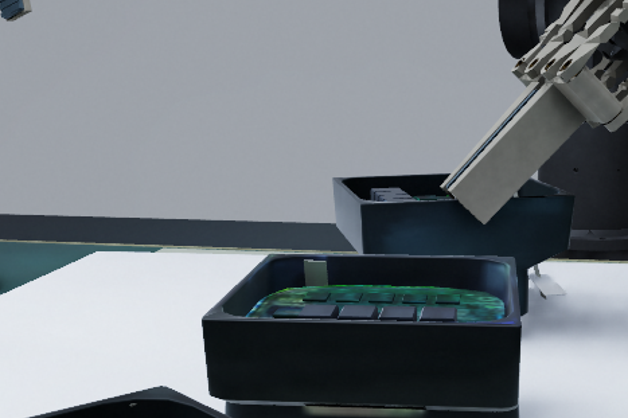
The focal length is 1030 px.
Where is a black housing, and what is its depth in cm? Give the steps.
Position in the image: (461, 417)
Edge pixels: (205, 360), (520, 365)
Apparent span = sqrt((520 - 205)^2 + (365 - 360)^2) = 315 px
True span: about 8.6 cm
Distance from the camera = focal length * true span / apparent span = 1030 * 8.6 / 315 = 28.1 cm
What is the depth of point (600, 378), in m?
0.392
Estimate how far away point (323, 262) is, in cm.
36.1
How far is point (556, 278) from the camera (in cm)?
55.6
